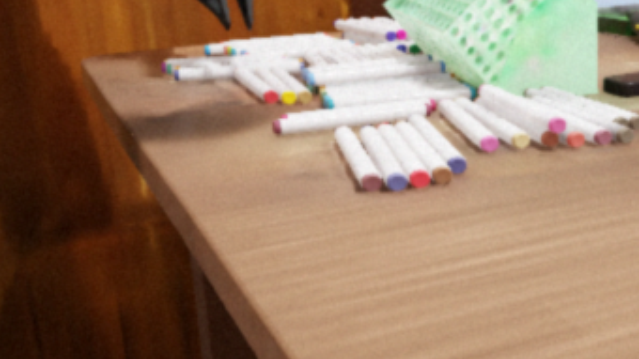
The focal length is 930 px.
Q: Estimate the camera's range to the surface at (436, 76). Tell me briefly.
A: 100.4 cm, roughly.
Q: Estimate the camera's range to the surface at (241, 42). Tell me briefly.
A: 127.7 cm, roughly.
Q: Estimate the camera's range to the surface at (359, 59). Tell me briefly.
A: 112.4 cm, roughly.
